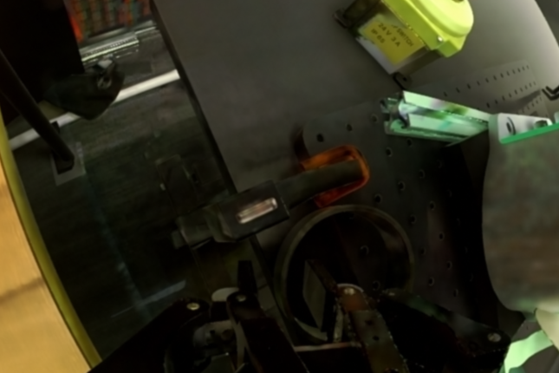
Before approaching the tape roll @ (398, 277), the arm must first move 7.8cm to the right and 0.7cm down.
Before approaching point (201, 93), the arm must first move 4.0cm to the left and 9.9cm up.
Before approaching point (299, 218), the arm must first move 1.9cm to the right and 2.4cm up.
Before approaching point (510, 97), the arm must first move 31.4cm to the right and 14.2cm up.
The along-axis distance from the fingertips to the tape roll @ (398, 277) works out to 0.5cm.
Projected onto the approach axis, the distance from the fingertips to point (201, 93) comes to 4.5cm.
